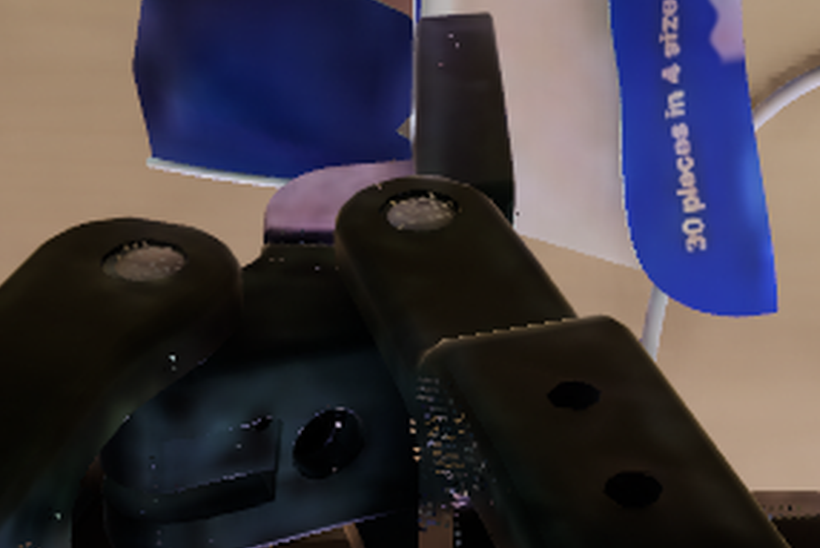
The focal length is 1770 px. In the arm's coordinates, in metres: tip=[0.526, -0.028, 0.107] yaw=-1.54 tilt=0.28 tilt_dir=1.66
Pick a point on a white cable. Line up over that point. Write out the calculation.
White cable: at (798, 81)
Spot straight below the gripper: (727, 13)
Gap right in the image ≈ 0.005 m
Gap up in the image ≈ -0.059 m
Image right, in the arm's axes = (cos(yaw), sin(yaw)) = (cos(-1.54), sin(-1.54)) = (0.031, -1.000)
Image up, in the arm's axes = (-sin(yaw), cos(yaw)) = (1.000, 0.031)
Move = gap right · image right + gap up · image up = 0.005 · (0.031, -1.000) + (-0.059) · (1.000, 0.031) = (-0.059, -0.007) m
New position = tip + move = (0.526, -0.028) + (-0.059, -0.007) = (0.467, -0.035) m
Length of the move = √((-0.059)² + (-0.007)²) = 0.059 m
Already lined up (within 0.02 m)? 0.059 ≥ 0.02, so no
